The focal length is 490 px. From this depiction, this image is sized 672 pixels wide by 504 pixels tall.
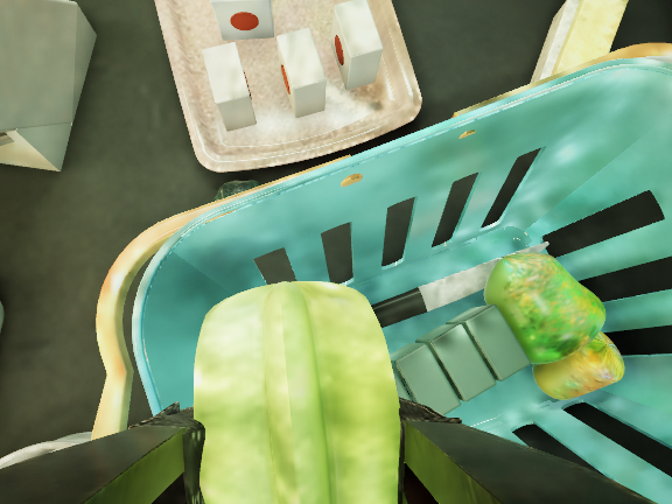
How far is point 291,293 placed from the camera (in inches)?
4.19

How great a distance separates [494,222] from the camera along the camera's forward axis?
31.2 cm

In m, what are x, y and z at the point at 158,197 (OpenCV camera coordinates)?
(-0.113, -0.034, 0.304)

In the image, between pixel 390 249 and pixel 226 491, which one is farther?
pixel 390 249

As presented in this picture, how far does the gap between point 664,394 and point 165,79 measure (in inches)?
13.33

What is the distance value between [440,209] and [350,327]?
0.145m

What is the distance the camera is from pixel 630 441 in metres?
0.292

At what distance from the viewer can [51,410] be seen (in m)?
0.278

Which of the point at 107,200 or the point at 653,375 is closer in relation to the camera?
the point at 653,375

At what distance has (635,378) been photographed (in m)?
0.265

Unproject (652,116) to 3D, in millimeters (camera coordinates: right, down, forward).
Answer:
(130, -56, 207)

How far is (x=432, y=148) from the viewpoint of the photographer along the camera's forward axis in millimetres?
189

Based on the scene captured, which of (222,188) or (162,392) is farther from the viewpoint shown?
(222,188)

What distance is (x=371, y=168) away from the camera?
0.184m

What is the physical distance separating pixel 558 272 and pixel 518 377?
0.074 metres

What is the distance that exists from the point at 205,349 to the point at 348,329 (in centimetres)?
3.3

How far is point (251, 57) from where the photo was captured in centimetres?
32.0
